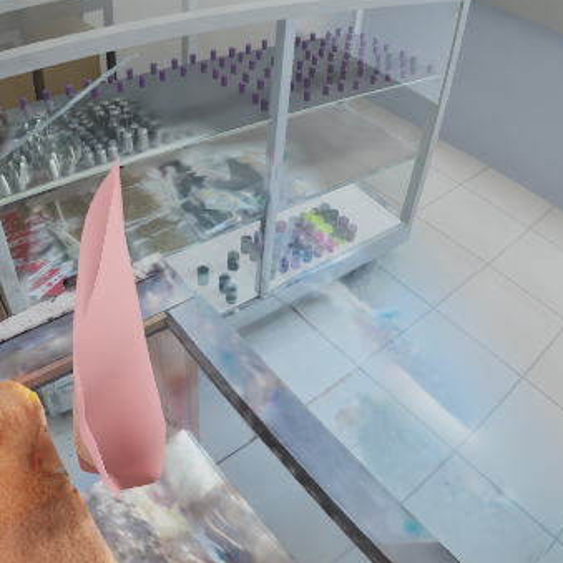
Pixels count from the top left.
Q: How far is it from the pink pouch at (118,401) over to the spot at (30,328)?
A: About 22.3 cm
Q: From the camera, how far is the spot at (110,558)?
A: About 30.8 cm
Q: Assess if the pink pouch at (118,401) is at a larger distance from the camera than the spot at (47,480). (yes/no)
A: No
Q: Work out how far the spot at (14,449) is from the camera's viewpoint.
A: About 35.1 cm
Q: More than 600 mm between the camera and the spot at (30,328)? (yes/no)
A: No
